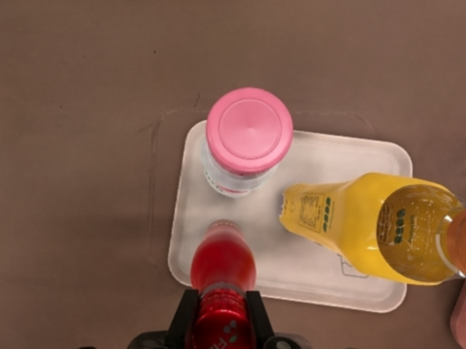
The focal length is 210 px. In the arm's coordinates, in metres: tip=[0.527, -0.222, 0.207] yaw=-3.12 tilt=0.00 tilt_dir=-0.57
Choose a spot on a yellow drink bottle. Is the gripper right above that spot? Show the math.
Yellow drink bottle: pixel (341, 216)
Spot straight below the gripper: (224, 240)
Offset right in the picture ≈ 0.076 m
Offset up in the picture ≈ 0.044 m
Picture right, in the arm's axes = (cos(yaw), sin(yaw)) = (cos(-3.12), sin(-3.12)) = (-1.000, -0.022)
Picture up, in the arm's axes = (-sin(yaw), cos(yaw)) = (0.022, -1.000)
Move = offset right × picture right + offset up × picture up = 0.076 × (-1.000, -0.022) + 0.044 × (0.022, -1.000) = (-0.075, -0.046) m
New position = tip + move = (0.527, -0.222) + (-0.075, -0.046) = (0.452, -0.268) m
Distance to move = √((-0.075)² + (-0.046)²) = 0.088 m
Lined up (within 0.02 m)? 0.088 ≥ 0.02, so no
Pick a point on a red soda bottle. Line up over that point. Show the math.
Red soda bottle: pixel (238, 268)
Spot straight below the gripper: (224, 240)
Offset right in the picture ≈ 0.009 m
Offset up in the picture ≈ 0.014 m (as if seen from straight overhead; perspective puts the point's pixel below the landing spot)
Picture right, in the arm's axes = (cos(yaw), sin(yaw)) = (cos(-3.12), sin(-3.12)) = (-1.000, -0.022)
Picture up, in the arm's axes = (-sin(yaw), cos(yaw)) = (0.022, -1.000)
Move = offset right × picture right + offset up × picture up = 0.009 × (-1.000, -0.022) + 0.014 × (0.022, -1.000) = (-0.009, -0.014) m
New position = tip + move = (0.527, -0.222) + (-0.009, -0.014) = (0.518, -0.236) m
Distance to move = √((-0.009)² + (-0.014)²) = 0.017 m
Lined up to begin with (within 0.02 m)? 0.017 < 0.02, so yes
